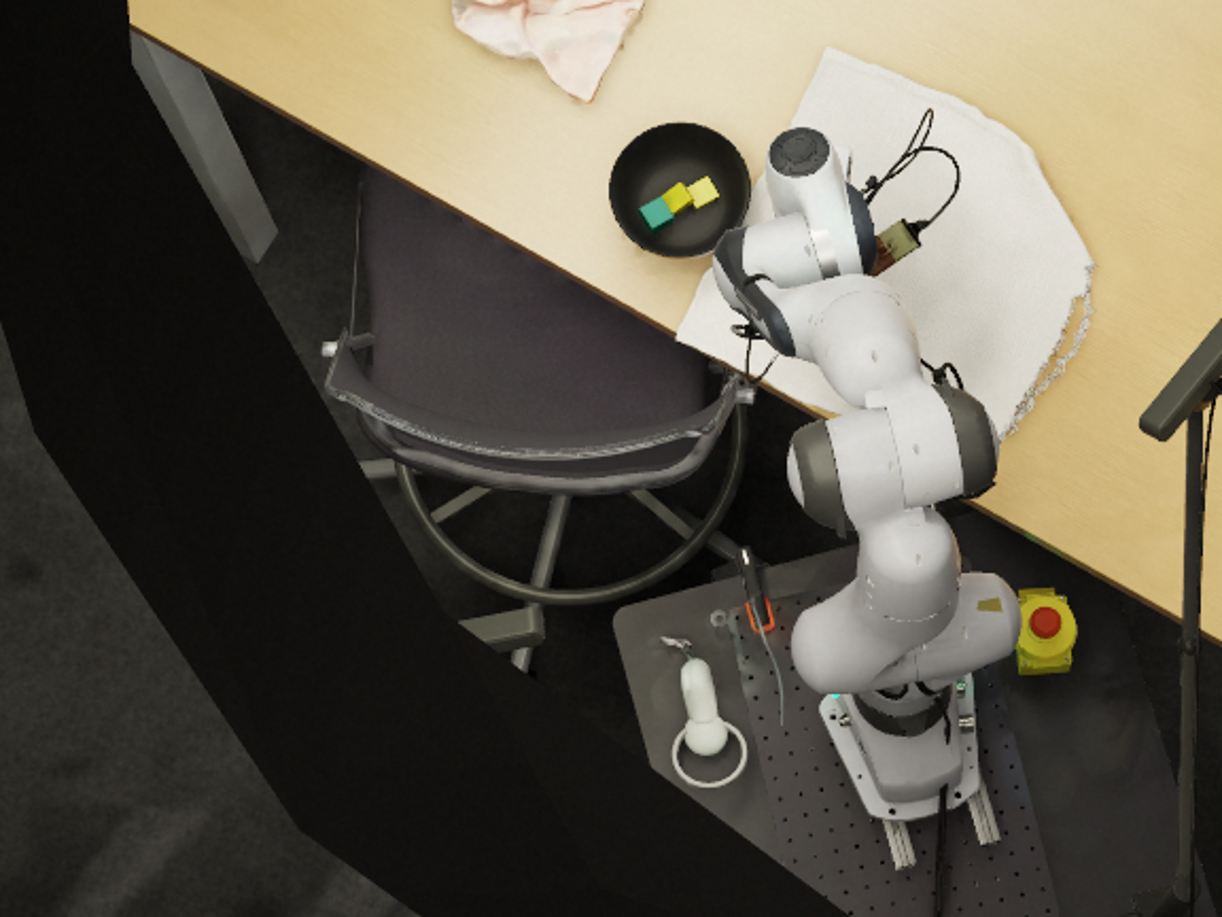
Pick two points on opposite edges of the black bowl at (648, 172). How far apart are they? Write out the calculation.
Actual size ~ 16.8 cm
Edge pixels: (630, 238), (728, 140)
Size in the image = sqrt((728 - 630)**2 + (238 - 140)**2) = 139 px
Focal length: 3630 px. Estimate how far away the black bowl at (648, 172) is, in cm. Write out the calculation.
Depth = focal length * actual size / size in the image = 3630 * 16.8 / 139 = 438.7 cm
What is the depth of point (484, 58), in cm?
448.5
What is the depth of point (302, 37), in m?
4.494
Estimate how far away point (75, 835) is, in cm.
526.3
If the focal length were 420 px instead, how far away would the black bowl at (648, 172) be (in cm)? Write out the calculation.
Depth = focal length * actual size / size in the image = 420 * 16.8 / 139 = 50.8 cm
